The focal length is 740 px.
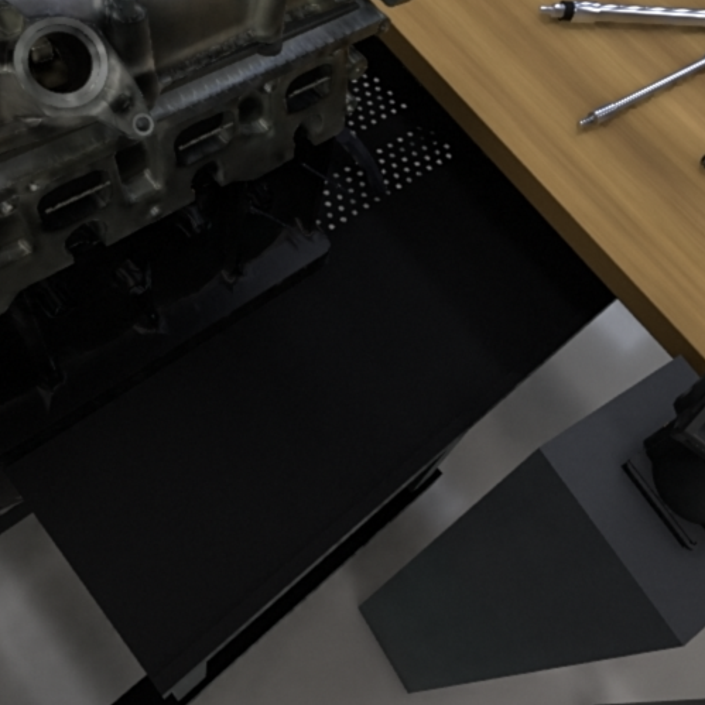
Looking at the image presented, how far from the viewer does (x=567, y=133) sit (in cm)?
60.3

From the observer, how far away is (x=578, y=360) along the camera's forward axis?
4.602 feet

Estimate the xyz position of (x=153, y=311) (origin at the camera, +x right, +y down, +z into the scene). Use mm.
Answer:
(-149, -32, 562)

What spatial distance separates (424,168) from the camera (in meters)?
0.729

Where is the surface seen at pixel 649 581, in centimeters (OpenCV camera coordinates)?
(18.1, 13.8, 44.9)

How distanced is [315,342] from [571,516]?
25.0cm

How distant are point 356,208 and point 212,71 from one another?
0.317 meters

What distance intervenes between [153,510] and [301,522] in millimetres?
105

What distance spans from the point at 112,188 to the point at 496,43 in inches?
15.71

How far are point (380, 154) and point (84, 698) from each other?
83.9 centimetres

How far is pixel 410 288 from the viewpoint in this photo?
66.0 centimetres

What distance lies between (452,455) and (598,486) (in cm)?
81.6

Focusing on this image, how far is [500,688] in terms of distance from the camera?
3.710 ft

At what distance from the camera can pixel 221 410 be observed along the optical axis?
0.578 metres

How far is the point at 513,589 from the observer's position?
612 millimetres

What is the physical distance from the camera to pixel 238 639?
38.80 inches

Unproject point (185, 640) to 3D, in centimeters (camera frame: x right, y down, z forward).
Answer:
(-10.9, 18.8, 50.3)

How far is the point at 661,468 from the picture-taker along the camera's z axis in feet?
1.493
